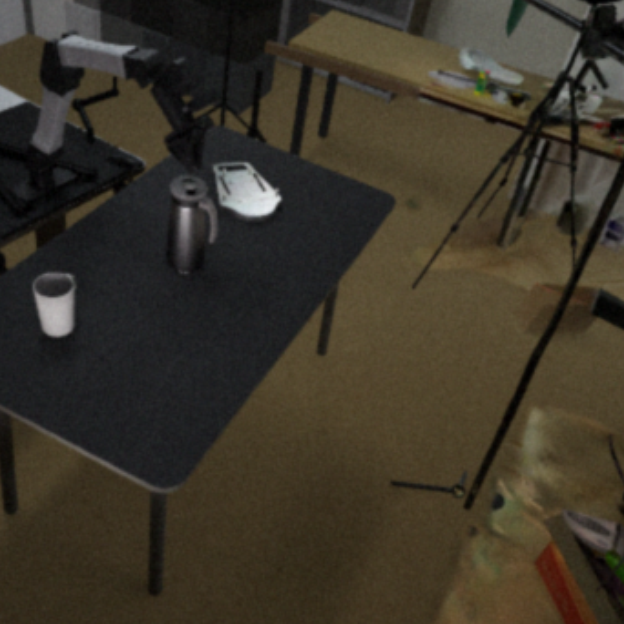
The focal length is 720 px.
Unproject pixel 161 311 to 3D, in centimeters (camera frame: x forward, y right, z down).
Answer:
(175.1, -36.5, -0.2)

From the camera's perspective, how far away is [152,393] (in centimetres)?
156.1

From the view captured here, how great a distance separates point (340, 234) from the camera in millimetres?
2102

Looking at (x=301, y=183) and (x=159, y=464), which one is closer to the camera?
(x=159, y=464)

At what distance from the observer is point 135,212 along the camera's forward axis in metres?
2.021

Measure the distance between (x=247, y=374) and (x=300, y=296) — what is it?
0.316 m

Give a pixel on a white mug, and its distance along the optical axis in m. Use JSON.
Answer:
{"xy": [55, 307], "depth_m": 1.569}

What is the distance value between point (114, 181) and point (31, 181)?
0.239 m

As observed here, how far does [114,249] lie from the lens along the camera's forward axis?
6.205 feet

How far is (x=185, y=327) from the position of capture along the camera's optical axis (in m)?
1.723

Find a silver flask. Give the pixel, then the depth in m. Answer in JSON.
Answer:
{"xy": [192, 256], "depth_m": 1.835}

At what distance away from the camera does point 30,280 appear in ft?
5.764

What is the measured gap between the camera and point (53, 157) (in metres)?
1.938

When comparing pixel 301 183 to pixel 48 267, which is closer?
pixel 48 267

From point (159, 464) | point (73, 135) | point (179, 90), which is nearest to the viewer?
point (159, 464)

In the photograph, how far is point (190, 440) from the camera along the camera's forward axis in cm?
148.6

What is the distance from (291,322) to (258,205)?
0.469m

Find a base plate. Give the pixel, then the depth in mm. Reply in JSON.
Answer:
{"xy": [263, 201], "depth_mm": 2124}

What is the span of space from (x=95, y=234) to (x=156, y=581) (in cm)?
92.3

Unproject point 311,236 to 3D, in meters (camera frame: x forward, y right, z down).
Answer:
(2.072, -0.004, -0.217)
